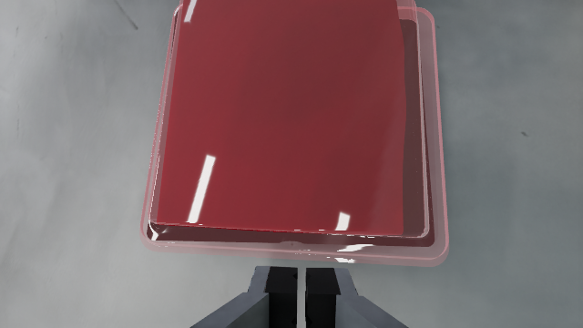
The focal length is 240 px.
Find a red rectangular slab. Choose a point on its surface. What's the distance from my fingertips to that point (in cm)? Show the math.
Where the fingertips would meet: at (301, 283), depth ≈ 8.8 cm
Red rectangular slab: at (260, 162), depth ≈ 11.5 cm
Forward = object depth - fingertip depth = 11.5 - 8.8 = 2.7 cm
Right of the fingertips ≈ -1.8 cm
Down from the fingertips ≈ -4.4 cm
Straight-line distance = √(forward² + right² + down²) = √(2.7² + (-1.8)² + (-4.4)²) = 5.5 cm
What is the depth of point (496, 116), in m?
0.180
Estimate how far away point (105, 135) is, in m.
0.183
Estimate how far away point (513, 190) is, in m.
0.170
